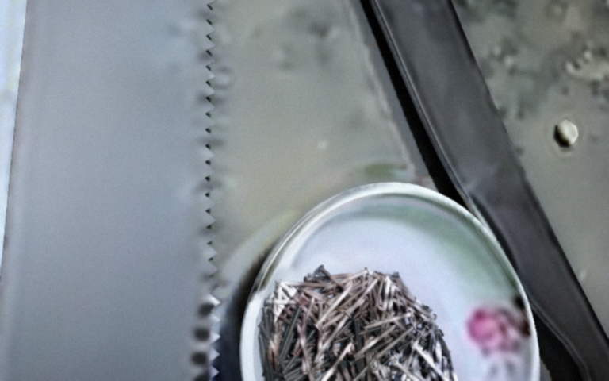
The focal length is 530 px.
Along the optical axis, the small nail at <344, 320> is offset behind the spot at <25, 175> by 2.9 centimeters.
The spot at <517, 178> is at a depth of 20.8 centimeters.
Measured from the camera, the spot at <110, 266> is 15.0 centimeters away.
